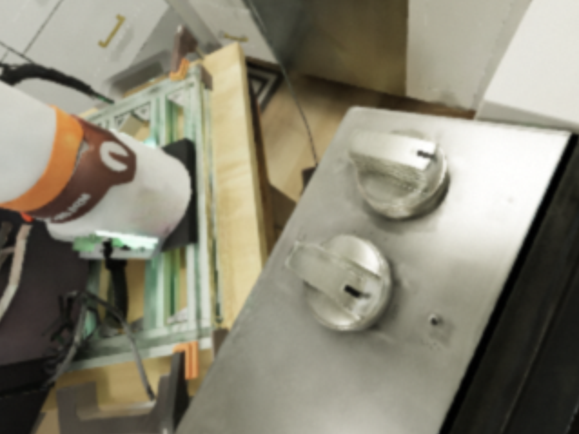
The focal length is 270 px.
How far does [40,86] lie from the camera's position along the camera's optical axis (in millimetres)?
1043

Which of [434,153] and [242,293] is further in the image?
[242,293]

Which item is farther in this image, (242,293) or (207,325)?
(242,293)

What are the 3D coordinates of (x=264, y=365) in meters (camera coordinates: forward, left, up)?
(0.179, 0.014, -0.094)

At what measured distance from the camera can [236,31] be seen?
1195 mm

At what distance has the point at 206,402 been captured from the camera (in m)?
0.197

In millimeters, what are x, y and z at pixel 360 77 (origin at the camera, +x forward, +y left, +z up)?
(1020, -291, 553)

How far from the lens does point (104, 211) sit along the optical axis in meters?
0.338

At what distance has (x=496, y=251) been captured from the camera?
123 millimetres

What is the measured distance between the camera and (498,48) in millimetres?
632

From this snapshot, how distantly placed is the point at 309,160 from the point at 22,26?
1.071 m

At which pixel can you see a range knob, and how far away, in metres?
(360, 289), 0.117 metres

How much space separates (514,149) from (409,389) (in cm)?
13.2

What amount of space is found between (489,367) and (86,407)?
52.5 cm

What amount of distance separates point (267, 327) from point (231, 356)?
0.035 meters

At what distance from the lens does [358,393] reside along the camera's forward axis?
141mm

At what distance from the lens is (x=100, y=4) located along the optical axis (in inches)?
41.40

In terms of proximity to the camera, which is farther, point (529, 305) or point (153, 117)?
point (153, 117)
